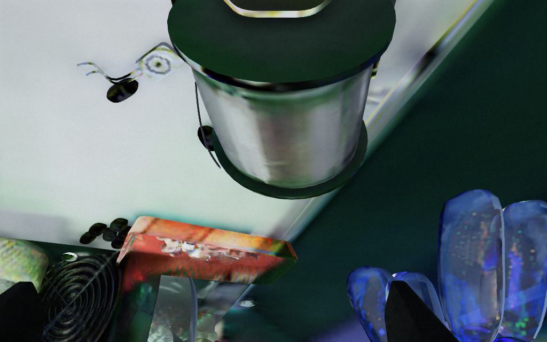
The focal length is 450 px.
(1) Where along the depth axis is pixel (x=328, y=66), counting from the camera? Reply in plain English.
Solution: Judging by eye, pixel (x=328, y=66) is 12 cm from the camera.
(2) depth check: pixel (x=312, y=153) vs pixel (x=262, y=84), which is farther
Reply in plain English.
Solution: Between pixel (x=312, y=153) and pixel (x=262, y=84), the one lying at greater depth is pixel (x=312, y=153).
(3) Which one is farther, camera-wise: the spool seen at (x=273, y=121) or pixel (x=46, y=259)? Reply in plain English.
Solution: Comparing the spool seen at (x=273, y=121) with pixel (x=46, y=259), the object at greater depth is pixel (x=46, y=259).
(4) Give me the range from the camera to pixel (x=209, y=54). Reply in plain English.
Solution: The camera sees pixel (x=209, y=54) at a depth of 12 cm.
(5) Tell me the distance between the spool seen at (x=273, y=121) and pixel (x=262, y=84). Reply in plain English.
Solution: As the crow flies, the spool seen at (x=273, y=121) to pixel (x=262, y=84) is 2 cm.
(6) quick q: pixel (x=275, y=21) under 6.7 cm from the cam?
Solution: nope
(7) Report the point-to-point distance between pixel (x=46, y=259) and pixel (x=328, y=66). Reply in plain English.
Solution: A straight line from pixel (x=46, y=259) to pixel (x=328, y=66) would be 41 cm long.
